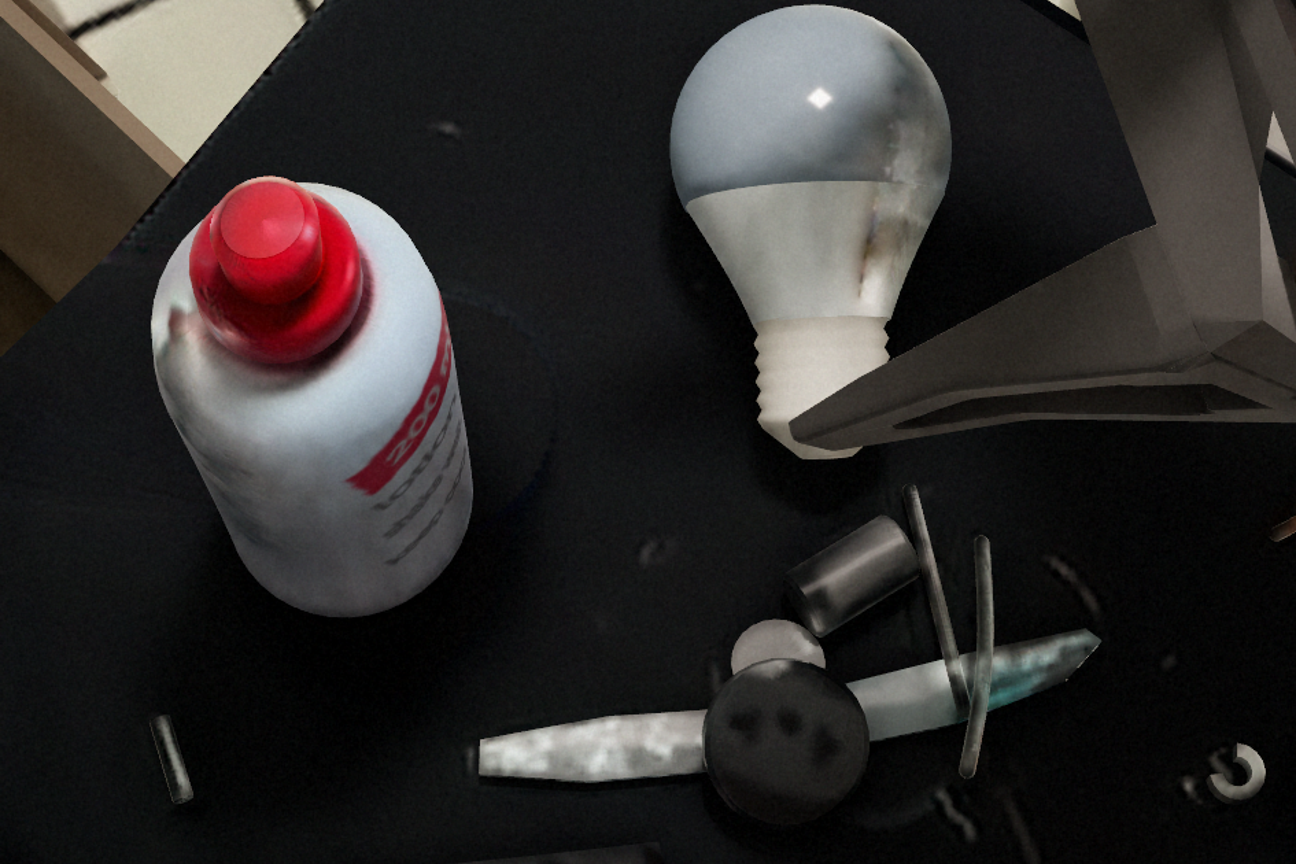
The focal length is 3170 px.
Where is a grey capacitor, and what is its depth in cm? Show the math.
Position in the image: (860, 576)
Edges: (795, 610), (907, 540)
Span in pixels = √((907 − 795)² + (610 − 540)²) = 132 px
Physical span ≈ 2.5 cm
Distance = focal length × physical span / span in pixels = 3170 × 2.5 / 132 = 60.0 cm
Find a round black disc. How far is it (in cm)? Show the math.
Position in the image: (781, 759)
Edges: (724, 683), (845, 803)
Span in pixels = √((845 − 724)² + (803 − 683)²) = 170 px
Physical span ≈ 3.1 cm
Distance = focal length × physical span / span in pixels = 3170 × 3.1 / 170 = 57.8 cm
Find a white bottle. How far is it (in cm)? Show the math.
Position in the image: (281, 457)
Edges: (192, 457), (452, 351)
Span in pixels = √((452 − 192)² + (457 − 351)²) = 281 px
Physical span ≈ 4.5 cm
Distance = focal length × physical span / span in pixels = 3170 × 4.5 / 281 = 50.8 cm
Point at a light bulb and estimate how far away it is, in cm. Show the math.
Position in the image: (824, 155)
Edges: (674, 183), (911, 262)
Span in pixels = √((911 − 674)² + (262 − 183)²) = 250 px
Physical span ≈ 4.8 cm
Distance = focal length × physical span / span in pixels = 3170 × 4.8 / 250 = 60.9 cm
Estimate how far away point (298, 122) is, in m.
0.639
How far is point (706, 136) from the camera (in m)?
0.598
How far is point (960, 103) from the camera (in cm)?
65.2
